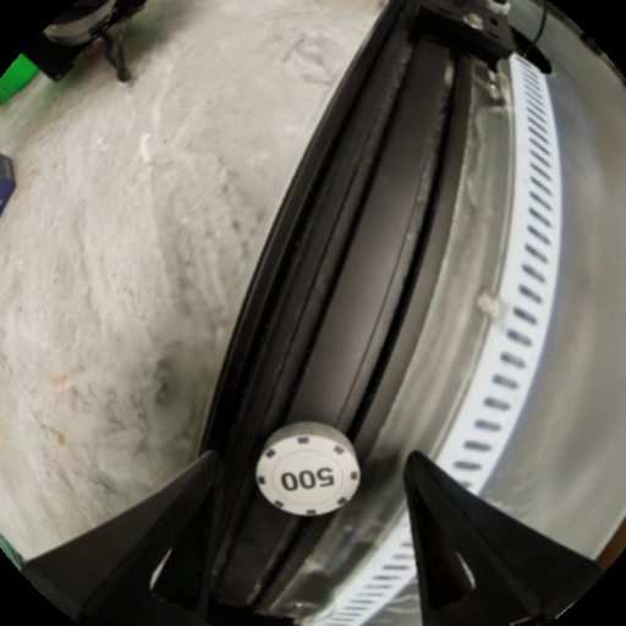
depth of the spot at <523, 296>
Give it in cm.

About 10.0 cm

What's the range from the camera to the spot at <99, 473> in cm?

About 10.5 cm

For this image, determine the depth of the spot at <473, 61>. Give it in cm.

About 10.1 cm

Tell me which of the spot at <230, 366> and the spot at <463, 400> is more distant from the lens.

The spot at <230, 366>

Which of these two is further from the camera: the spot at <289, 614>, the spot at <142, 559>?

The spot at <289, 614>

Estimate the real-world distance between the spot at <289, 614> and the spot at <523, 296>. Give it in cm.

About 24.4 cm

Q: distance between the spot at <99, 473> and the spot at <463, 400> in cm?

About 20.2 cm

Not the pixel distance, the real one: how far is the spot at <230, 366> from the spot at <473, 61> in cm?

About 24.6 cm

